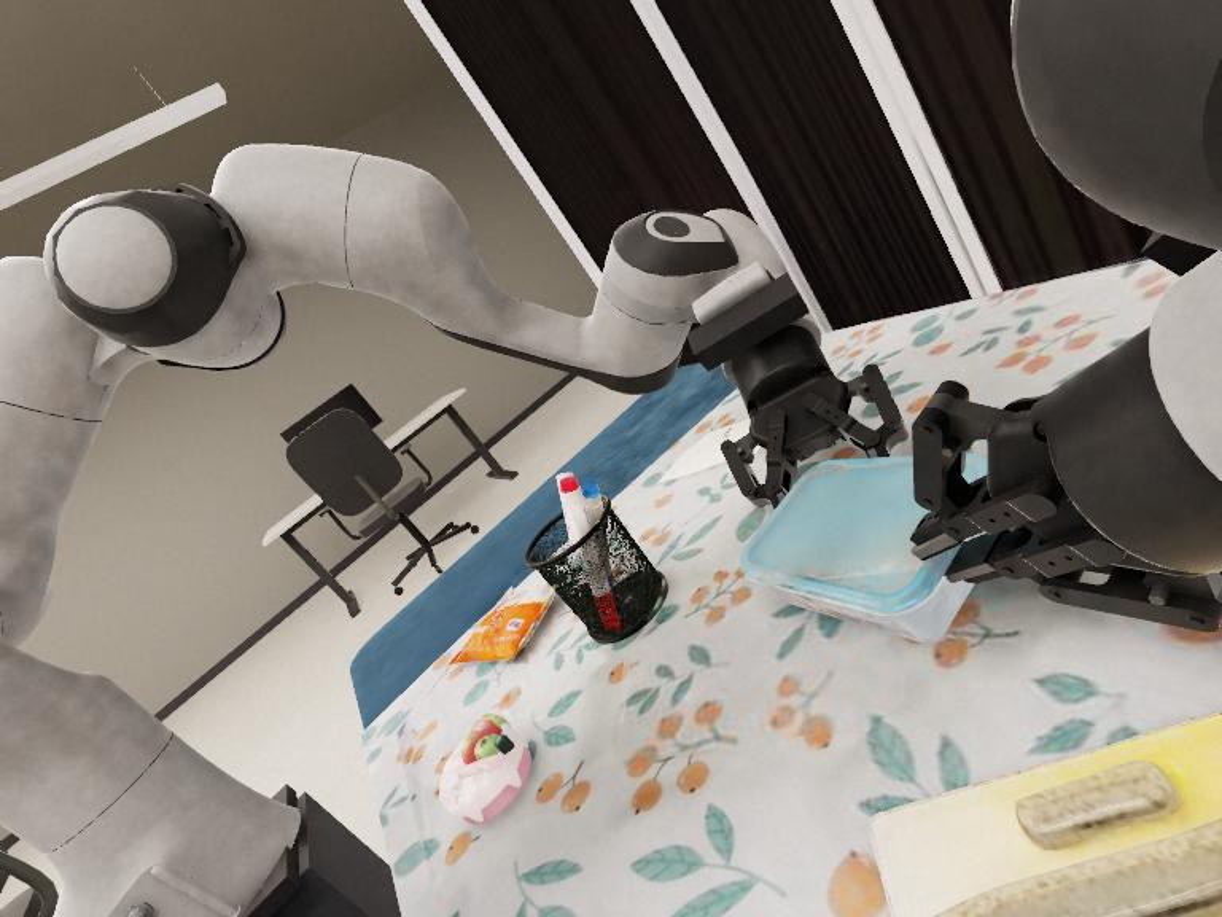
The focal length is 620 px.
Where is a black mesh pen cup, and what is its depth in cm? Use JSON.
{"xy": [637, 616], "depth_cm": 52.2}
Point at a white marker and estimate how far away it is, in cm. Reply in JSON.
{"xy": [579, 521], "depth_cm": 49.3}
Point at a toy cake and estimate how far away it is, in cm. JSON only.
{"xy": [486, 774], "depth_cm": 43.2}
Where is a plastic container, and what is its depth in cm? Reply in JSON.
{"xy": [947, 596], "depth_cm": 33.1}
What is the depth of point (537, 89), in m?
1.297
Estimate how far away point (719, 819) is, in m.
0.330
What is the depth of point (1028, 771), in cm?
25.7
